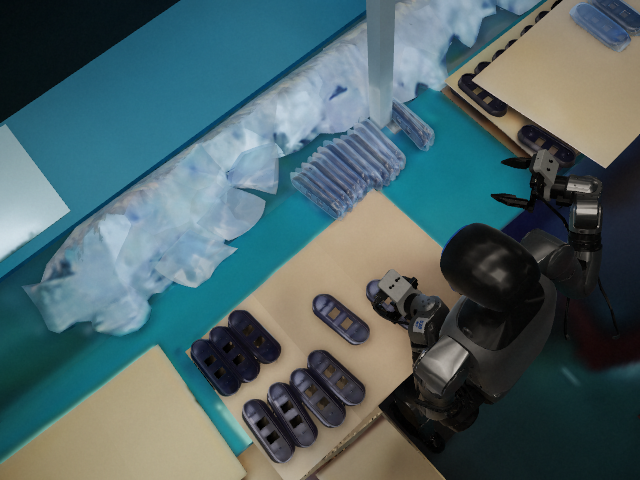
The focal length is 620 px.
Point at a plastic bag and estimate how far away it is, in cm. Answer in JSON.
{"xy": [182, 258], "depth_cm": 149.0}
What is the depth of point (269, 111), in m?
1.596
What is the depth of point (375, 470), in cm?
134.6
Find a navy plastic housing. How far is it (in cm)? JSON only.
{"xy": [263, 351], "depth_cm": 139.4}
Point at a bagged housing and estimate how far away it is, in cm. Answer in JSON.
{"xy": [364, 164], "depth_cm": 150.6}
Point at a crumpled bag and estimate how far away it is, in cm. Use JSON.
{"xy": [222, 145], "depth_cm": 158.8}
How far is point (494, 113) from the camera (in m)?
1.552
